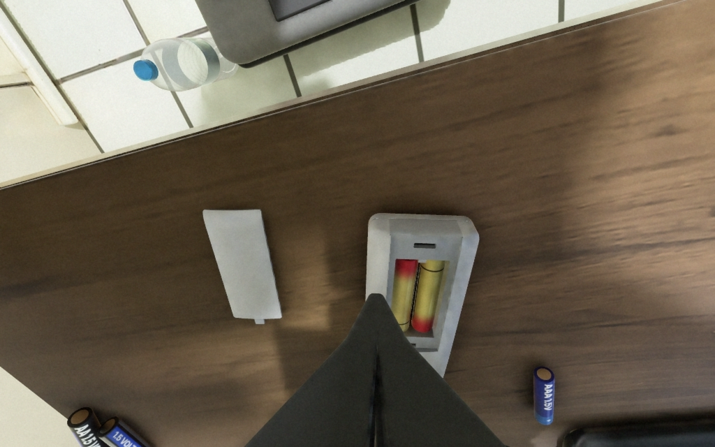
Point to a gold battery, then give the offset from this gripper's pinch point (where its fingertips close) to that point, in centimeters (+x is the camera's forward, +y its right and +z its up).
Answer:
(422, 316), offset (3.1, 2.3, -1.3)

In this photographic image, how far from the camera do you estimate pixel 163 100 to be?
32.89 inches

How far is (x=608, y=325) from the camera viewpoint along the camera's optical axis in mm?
166

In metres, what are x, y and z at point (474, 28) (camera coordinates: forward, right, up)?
(0.724, 0.266, 0.442)

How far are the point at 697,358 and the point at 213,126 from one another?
0.898 ft

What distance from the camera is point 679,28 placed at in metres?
0.101

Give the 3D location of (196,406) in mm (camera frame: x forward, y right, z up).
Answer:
(223, -113, -128)

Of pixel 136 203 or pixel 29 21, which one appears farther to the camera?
pixel 29 21

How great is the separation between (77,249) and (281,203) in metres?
0.109

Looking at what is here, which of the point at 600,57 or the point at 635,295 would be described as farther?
the point at 635,295

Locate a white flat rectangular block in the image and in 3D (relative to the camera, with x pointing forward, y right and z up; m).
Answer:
(244, 229), at (0.143, -0.051, -0.003)

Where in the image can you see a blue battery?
[544,387]

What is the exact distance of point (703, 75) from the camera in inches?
4.22

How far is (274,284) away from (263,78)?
77.3 centimetres

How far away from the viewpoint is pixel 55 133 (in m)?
0.805

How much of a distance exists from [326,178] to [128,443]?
0.257m

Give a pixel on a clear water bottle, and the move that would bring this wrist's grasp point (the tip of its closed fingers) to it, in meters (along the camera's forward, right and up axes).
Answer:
(178, 67), offset (0.429, -0.312, 0.296)

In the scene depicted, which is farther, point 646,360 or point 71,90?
point 71,90

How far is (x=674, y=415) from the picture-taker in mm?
202

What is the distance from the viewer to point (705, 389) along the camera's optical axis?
0.188m

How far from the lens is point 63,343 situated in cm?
19.5
